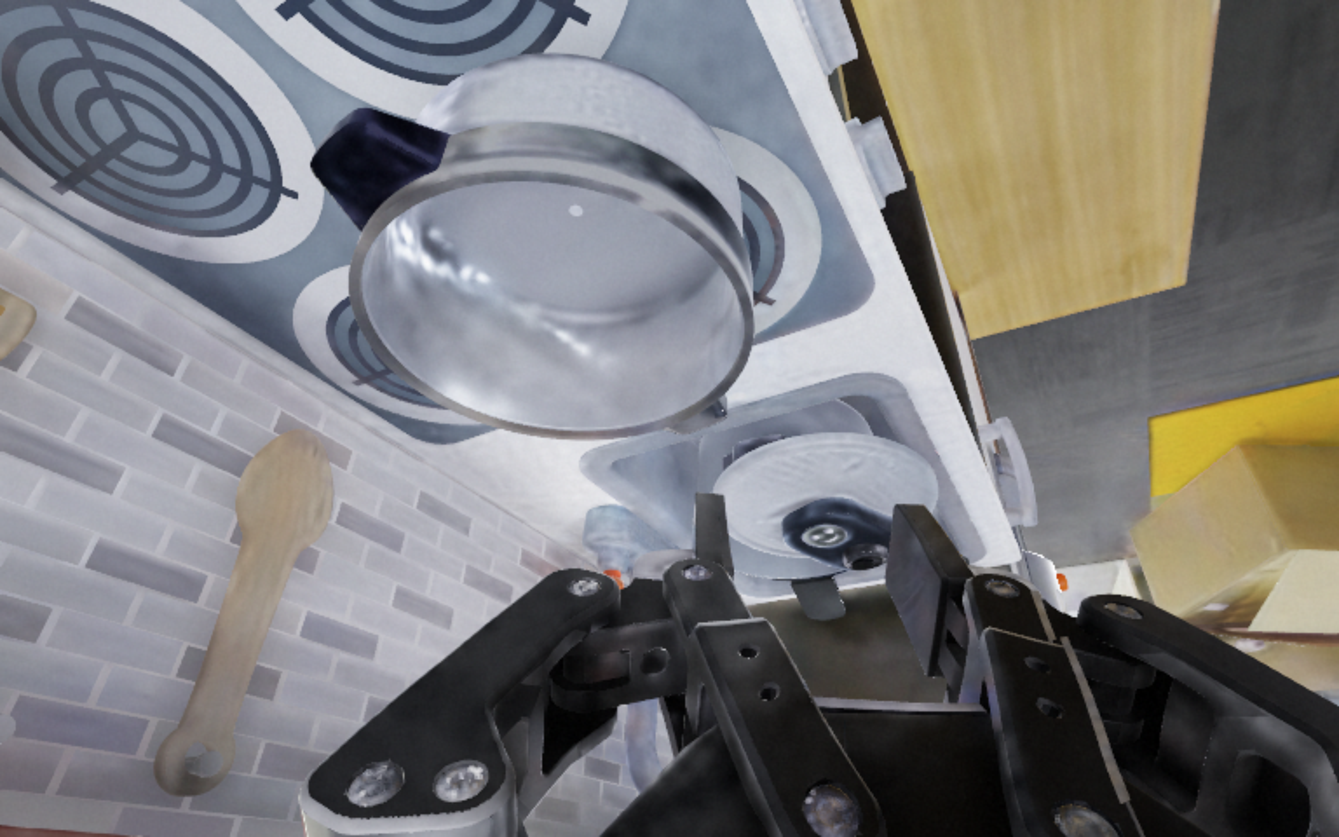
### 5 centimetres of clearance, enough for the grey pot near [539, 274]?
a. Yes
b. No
b.

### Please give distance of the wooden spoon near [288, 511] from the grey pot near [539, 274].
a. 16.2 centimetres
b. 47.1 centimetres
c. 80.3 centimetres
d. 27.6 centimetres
a.

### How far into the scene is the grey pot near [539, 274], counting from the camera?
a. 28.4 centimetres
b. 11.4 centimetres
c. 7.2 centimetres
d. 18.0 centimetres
a.

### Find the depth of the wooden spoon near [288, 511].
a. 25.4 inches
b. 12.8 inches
b.

